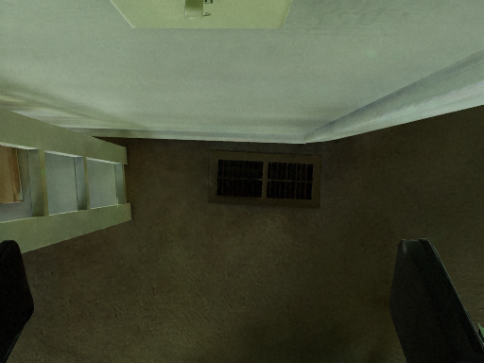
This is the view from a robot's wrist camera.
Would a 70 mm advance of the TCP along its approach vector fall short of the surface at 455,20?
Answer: yep
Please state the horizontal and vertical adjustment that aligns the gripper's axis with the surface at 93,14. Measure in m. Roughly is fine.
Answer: 0.07 to the left and 0.01 up
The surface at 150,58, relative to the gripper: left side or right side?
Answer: left
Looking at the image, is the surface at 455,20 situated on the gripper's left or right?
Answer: right
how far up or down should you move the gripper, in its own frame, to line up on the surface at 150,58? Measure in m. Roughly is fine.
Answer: 0.04 down
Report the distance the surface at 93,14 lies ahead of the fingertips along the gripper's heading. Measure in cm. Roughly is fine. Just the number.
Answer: 17
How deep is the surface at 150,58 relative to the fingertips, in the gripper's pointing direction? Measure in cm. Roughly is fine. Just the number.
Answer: 27
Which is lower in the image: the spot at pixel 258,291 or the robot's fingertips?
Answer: the spot at pixel 258,291
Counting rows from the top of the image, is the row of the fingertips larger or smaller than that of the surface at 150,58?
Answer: larger
